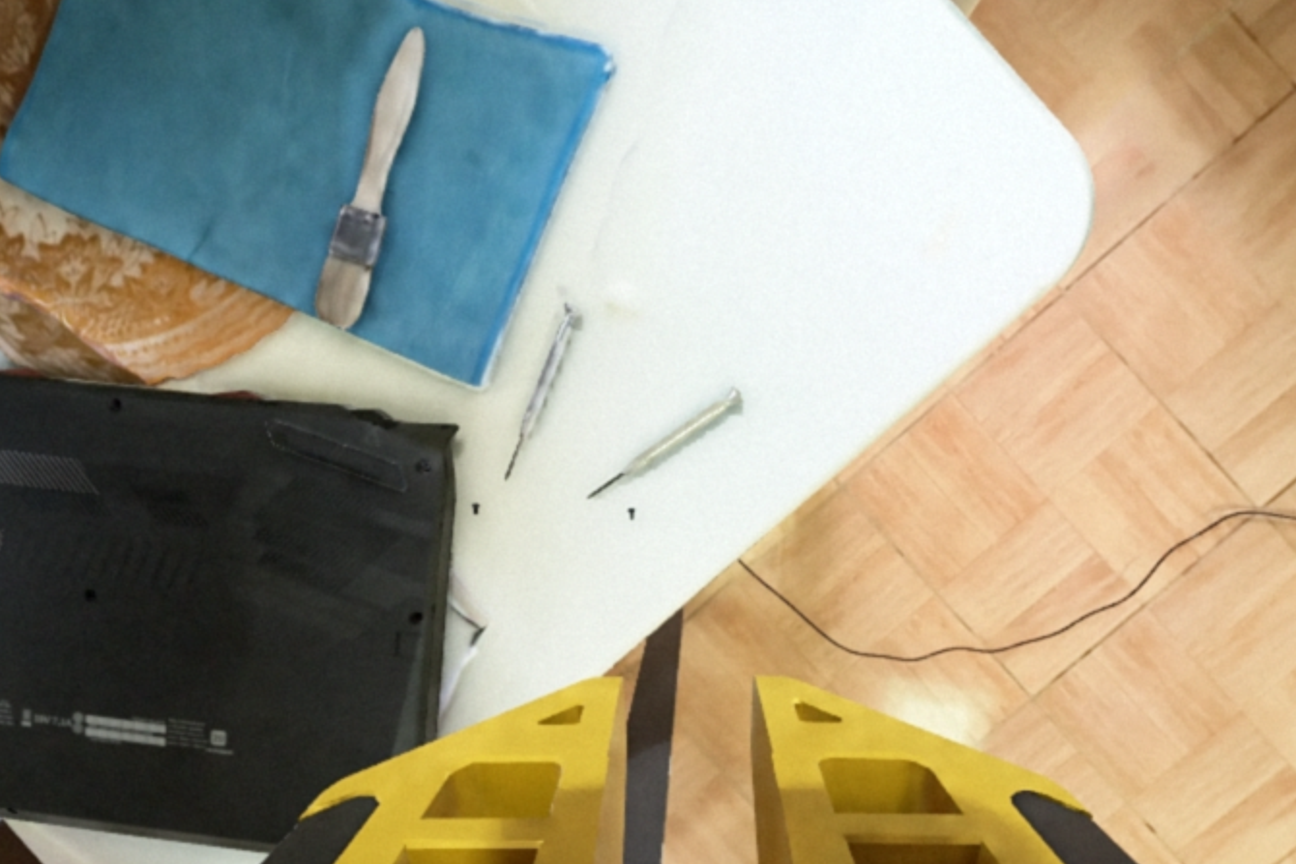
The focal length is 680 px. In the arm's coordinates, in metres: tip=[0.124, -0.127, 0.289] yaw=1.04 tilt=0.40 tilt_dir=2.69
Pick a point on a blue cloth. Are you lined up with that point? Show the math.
Blue cloth: pixel (219, 57)
Spot straight below the gripper: (697, 476)
Gap right in the image: about -0.259 m
Gap up in the image: about 0.230 m
Image right, in the arm's axes = (cos(yaw), sin(yaw)) = (cos(1.04), sin(1.04)) = (0.506, 0.862)
Image up, in the arm's axes = (-sin(yaw), cos(yaw)) = (-0.862, 0.506)
Move = gap right * image right + gap up * image up = -0.259 * (0.506, 0.862) + 0.230 * (-0.862, 0.506) = (-0.329, -0.107) m
Goal = tip + move = (0.124, -0.127) + (-0.329, -0.107) = (-0.205, -0.234) m
Distance to move = sqrt((-0.329)^2 + (-0.107)^2) = 0.346 m
Lined up (within 0.02 m)? 0.346 >= 0.02, so no
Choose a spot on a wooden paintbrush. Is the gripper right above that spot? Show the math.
Wooden paintbrush: pixel (387, 118)
Spot straight below the gripper: (697, 476)
Gap right in the image: about -0.163 m
Gap up in the image: about 0.192 m
Image right, in the arm's axes = (cos(yaw), sin(yaw)) = (cos(1.04), sin(1.04)) = (0.506, 0.862)
Image up, in the arm's axes = (-sin(yaw), cos(yaw)) = (-0.862, 0.506)
Move = gap right * image right + gap up * image up = -0.163 * (0.506, 0.862) + 0.192 * (-0.862, 0.506) = (-0.248, -0.043) m
Goal = tip + move = (0.124, -0.127) + (-0.248, -0.043) = (-0.124, -0.170) m
Distance to move = sqrt((-0.248)^2 + (-0.043)^2) = 0.252 m
Lined up (within 0.02 m)? 0.252 >= 0.02, so no
